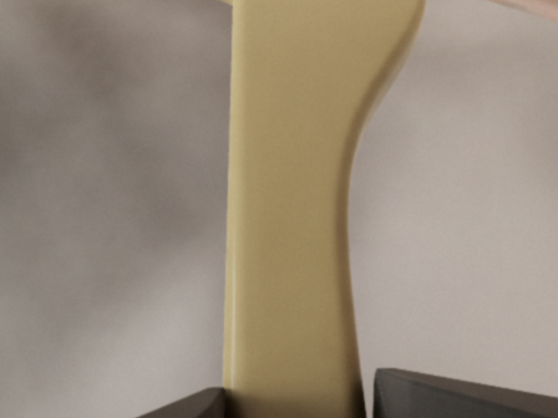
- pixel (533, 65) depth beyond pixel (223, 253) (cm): 6
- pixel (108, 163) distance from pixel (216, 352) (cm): 8
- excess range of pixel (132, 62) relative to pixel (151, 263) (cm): 6
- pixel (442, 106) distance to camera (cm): 19
